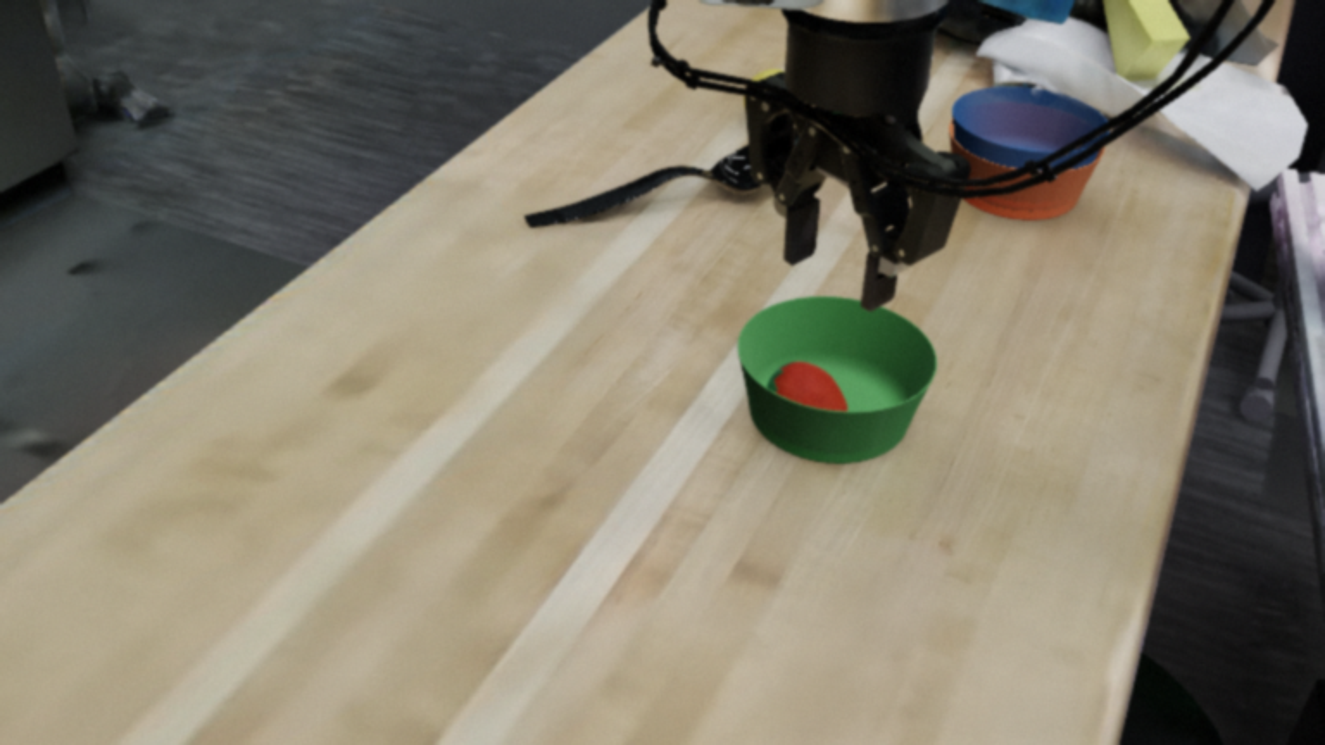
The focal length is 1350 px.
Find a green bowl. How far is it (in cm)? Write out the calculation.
Position in the image: (896, 349)
Edge pixels: (744, 380), (933, 380)
Size in the image = 933 - 744 = 189 px
Real size ~ 11.5 cm
Depth = focal length * real size / size in the image = 1350 * 11.5 / 189 = 82.1 cm
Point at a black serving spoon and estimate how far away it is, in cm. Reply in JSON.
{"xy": [728, 171], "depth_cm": 107.7}
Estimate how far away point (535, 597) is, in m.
0.707
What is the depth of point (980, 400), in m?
0.855
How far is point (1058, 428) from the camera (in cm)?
83.5
